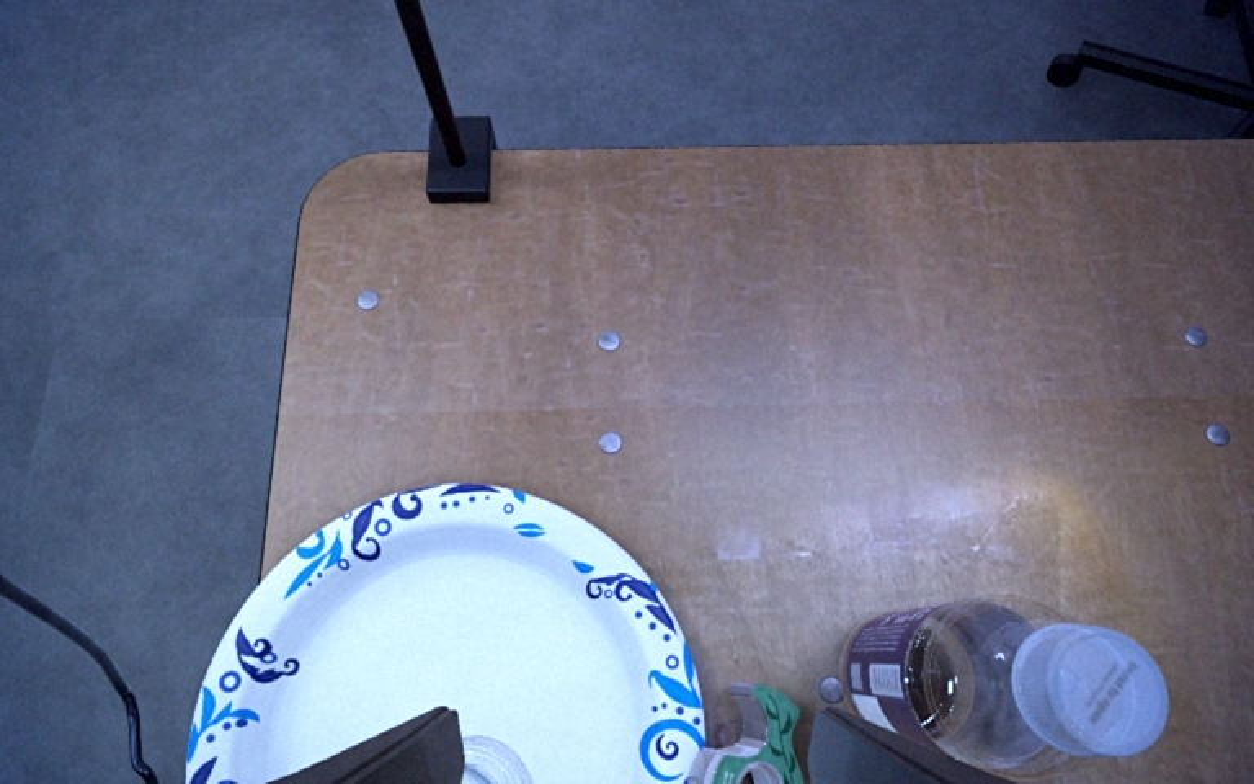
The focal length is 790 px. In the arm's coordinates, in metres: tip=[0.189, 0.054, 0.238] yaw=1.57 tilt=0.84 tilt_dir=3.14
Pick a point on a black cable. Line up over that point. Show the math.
Black cable: pixel (120, 685)
Spot straight below the gripper: (623, 676)
Offset right in the picture ≈ -0.158 m
Offset up in the picture ≈ 0.001 m
Picture right, in the arm's axes = (cos(yaw), sin(yaw)) = (cos(1.57), sin(1.57)) = (0.001, 1.000)
Picture up, in the arm's axes = (-sin(yaw), cos(yaw)) = (-1.000, 0.001)
Move = offset right * picture right + offset up * picture up = -0.158 * (0.001, 1.000) + 0.001 * (-1.000, 0.001) = (-0.001, -0.158) m
Target = tip + move = (0.189, 0.054) + (-0.001, -0.158) = (0.188, -0.104) m
Distance to move = sqrt((-0.001)^2 + (-0.158)^2) = 0.158 m
Lined up before moving (within 0.02 m)? 0.158 >= 0.02, so no
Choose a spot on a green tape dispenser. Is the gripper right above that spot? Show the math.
Green tape dispenser: pixel (756, 729)
Spot straight below the gripper: (623, 676)
Offset right in the picture ≈ 0.069 m
Offset up in the picture ≈ -0.025 m
Picture right, in the arm's axes = (cos(yaw), sin(yaw)) = (cos(1.57), sin(1.57)) = (0.001, 1.000)
Picture up, in the arm's axes = (-sin(yaw), cos(yaw)) = (-1.000, 0.001)
Move = offset right * picture right + offset up * picture up = 0.069 * (0.001, 1.000) + (-0.025) * (-1.000, 0.001) = (0.025, 0.069) m
Target = tip + move = (0.189, 0.054) + (0.025, 0.069) = (0.214, 0.123) m
Distance to move = sqrt(0.025^2 + 0.069^2) = 0.073 m
Lined up (within 0.02 m)? 0.073 >= 0.02, so no
